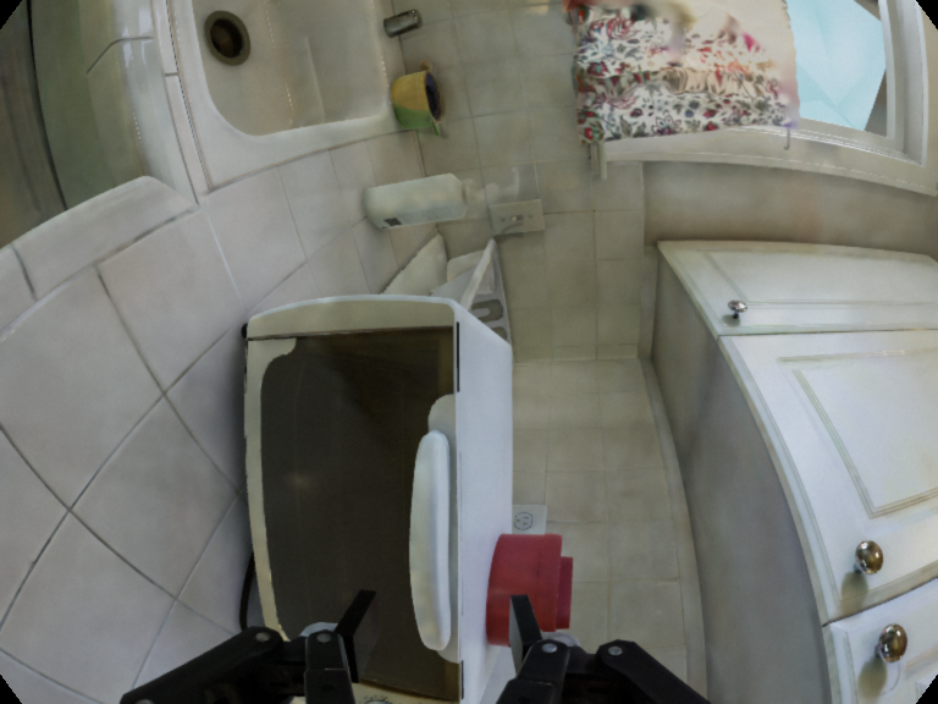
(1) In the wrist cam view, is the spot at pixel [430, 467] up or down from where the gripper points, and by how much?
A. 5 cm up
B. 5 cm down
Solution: A. 5 cm up
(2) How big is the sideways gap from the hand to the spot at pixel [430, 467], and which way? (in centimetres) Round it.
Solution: 1 cm left
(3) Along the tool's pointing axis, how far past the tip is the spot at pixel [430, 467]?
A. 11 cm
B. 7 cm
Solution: B. 7 cm
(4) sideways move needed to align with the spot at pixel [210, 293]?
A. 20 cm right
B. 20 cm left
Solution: B. 20 cm left
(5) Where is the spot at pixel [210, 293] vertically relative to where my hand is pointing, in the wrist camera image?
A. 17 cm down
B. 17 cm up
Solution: B. 17 cm up
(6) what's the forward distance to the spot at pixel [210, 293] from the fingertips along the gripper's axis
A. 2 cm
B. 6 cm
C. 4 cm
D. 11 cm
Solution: D. 11 cm
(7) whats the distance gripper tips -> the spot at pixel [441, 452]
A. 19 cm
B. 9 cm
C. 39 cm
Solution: B. 9 cm
